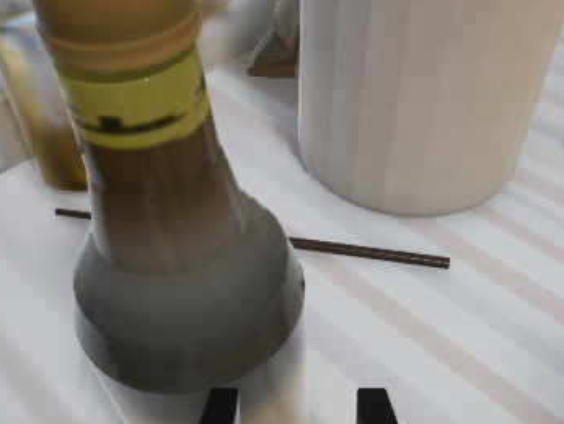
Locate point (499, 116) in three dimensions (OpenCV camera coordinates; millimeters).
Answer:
(120, -52, 320)

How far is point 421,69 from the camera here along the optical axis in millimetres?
296

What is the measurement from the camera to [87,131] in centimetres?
13.4

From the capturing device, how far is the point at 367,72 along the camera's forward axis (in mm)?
309

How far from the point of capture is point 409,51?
0.291 m

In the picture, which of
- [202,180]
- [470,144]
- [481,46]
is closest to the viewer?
[202,180]

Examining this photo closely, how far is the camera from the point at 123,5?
4.40 inches

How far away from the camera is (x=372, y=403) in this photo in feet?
0.447

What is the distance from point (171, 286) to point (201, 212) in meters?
0.023

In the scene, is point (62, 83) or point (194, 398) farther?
point (194, 398)

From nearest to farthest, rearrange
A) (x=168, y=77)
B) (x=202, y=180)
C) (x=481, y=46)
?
(x=168, y=77)
(x=202, y=180)
(x=481, y=46)

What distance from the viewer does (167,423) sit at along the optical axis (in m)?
0.187

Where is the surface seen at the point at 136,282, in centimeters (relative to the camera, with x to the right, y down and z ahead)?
(-4.0, 2.0, 16.0)

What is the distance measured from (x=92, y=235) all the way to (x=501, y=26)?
0.713ft

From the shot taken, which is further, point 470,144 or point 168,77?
point 470,144

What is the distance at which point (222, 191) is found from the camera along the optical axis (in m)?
0.157

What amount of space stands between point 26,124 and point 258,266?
0.248m

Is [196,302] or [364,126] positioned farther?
[364,126]

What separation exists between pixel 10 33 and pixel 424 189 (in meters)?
0.246

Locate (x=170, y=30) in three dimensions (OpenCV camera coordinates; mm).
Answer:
(-23, -37, 120)

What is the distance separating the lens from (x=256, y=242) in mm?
173

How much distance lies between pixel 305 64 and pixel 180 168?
23.0cm

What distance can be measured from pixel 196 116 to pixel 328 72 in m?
0.204
